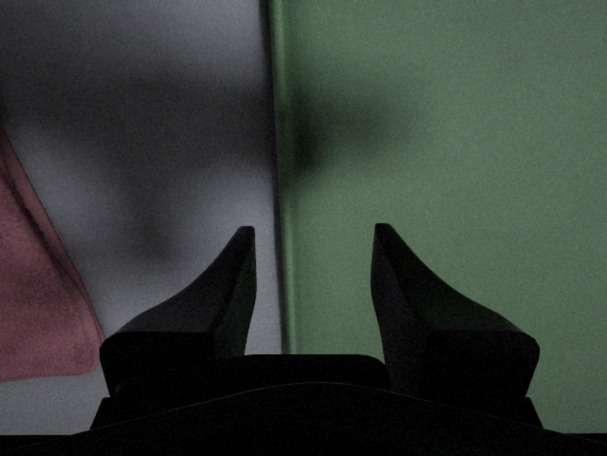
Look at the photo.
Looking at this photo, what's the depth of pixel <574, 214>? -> 22.7 centimeters.
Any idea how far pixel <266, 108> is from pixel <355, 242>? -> 7.6 centimeters.
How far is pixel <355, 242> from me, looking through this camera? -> 23.9 centimeters.
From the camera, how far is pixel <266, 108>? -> 20.4 centimeters.
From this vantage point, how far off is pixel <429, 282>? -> 12.8 centimeters.
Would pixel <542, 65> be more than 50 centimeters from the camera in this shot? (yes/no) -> No.
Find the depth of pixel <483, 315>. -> 10.8 centimeters.
